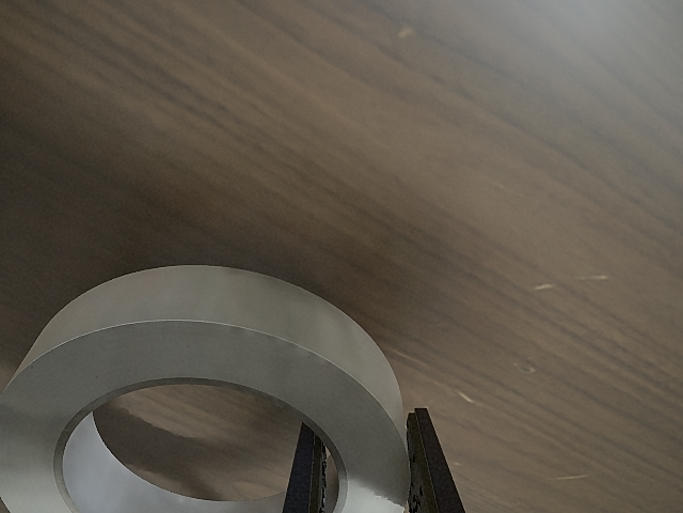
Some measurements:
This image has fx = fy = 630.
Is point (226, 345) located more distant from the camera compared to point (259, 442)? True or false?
false
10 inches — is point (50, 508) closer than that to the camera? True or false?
true
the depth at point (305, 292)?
approx. 6.7 inches
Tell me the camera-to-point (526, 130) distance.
approx. 7.0 inches
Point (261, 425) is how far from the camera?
approx. 9.4 inches
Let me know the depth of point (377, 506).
approx. 7.1 inches
